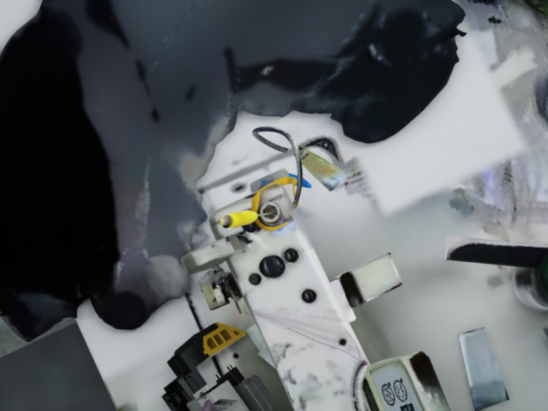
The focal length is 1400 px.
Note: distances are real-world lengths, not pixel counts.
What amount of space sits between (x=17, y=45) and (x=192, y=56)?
0.589 ft

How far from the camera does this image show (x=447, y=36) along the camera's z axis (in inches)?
56.51

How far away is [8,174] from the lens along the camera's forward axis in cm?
141.8

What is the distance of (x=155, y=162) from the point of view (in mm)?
1422

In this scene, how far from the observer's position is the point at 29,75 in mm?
1428

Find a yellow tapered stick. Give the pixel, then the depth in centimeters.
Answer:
(242, 220), 107.3 centimeters

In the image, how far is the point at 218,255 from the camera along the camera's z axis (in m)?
1.17

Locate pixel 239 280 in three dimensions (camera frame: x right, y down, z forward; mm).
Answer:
(-30, 64, 1202)

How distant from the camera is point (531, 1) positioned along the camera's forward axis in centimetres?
145.0

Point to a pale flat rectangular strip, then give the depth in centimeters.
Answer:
(472, 341), 143.1 centimeters

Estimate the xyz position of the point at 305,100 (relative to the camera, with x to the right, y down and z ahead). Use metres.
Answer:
(0.033, -0.108, 1.430)

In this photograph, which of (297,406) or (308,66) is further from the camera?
(308,66)

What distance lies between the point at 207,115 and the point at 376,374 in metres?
0.38

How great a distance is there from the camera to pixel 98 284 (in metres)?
1.41

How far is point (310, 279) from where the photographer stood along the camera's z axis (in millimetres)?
1199

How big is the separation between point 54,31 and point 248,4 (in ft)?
0.66

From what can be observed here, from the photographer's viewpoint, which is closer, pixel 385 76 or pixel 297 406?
pixel 297 406

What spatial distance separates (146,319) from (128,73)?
252mm
